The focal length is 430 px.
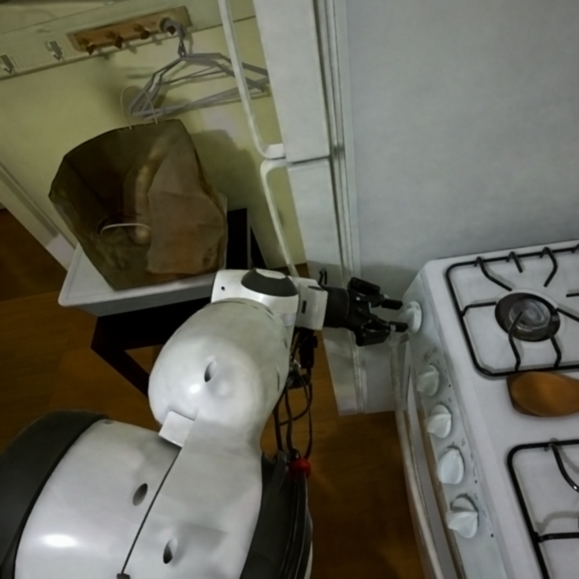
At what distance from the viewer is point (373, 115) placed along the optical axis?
632mm

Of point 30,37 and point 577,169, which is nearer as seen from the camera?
point 577,169

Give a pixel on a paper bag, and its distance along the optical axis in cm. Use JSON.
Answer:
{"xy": [115, 198], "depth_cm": 136.8}

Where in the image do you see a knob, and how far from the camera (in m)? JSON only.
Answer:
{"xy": [410, 318], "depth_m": 0.813}

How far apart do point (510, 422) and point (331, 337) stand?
539mm

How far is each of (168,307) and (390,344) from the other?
875 mm

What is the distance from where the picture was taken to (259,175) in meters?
1.66

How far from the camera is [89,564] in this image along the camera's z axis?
9.50 inches

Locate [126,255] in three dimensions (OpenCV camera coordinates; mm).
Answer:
(-521, -108, 1389)

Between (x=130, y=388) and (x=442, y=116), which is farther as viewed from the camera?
(x=130, y=388)

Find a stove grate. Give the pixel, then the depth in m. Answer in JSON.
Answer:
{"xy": [526, 516], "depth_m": 0.554}

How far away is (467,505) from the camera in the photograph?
1.995 feet

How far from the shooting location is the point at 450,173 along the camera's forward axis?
0.73m

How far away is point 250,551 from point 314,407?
1.44 m

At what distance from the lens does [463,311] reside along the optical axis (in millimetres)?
733

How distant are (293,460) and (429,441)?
559 millimetres

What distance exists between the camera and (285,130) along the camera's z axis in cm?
63.9

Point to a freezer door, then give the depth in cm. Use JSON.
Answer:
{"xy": [296, 116], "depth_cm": 62.2}

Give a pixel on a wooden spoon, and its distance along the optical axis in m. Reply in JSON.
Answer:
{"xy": [564, 398], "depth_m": 0.626}

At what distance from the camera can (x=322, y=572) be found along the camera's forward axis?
4.400ft

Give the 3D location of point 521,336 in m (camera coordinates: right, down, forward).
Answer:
(0.398, 0.080, 0.743)

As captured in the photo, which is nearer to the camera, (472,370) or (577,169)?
(472,370)
